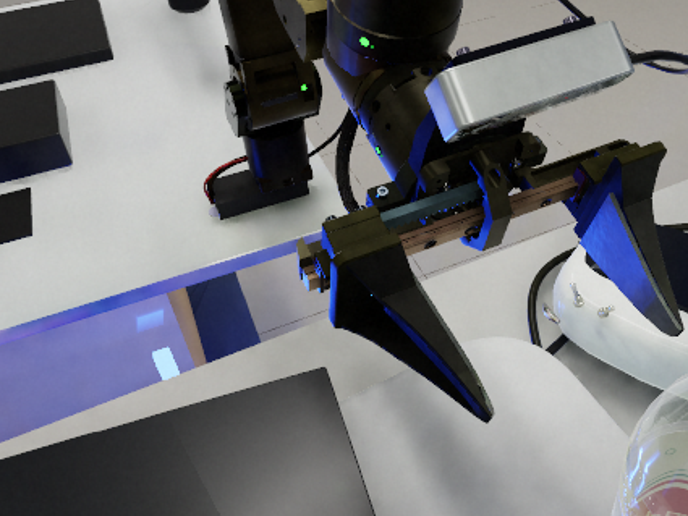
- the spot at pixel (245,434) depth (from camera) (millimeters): 405
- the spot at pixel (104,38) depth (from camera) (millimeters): 1008
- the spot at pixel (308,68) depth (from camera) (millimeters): 604
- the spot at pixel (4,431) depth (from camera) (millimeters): 884
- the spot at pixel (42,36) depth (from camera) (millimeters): 1030
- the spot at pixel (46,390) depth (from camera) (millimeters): 859
